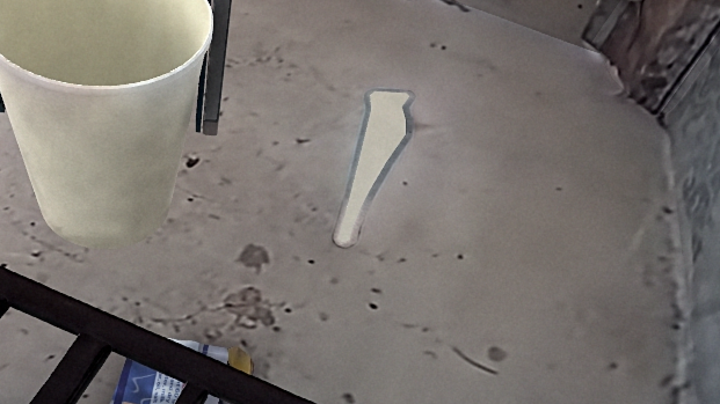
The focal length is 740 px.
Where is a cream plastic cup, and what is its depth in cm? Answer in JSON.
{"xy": [73, 53], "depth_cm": 32.4}
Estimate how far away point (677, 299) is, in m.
0.577
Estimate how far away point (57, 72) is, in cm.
32.5
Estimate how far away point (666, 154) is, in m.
0.695
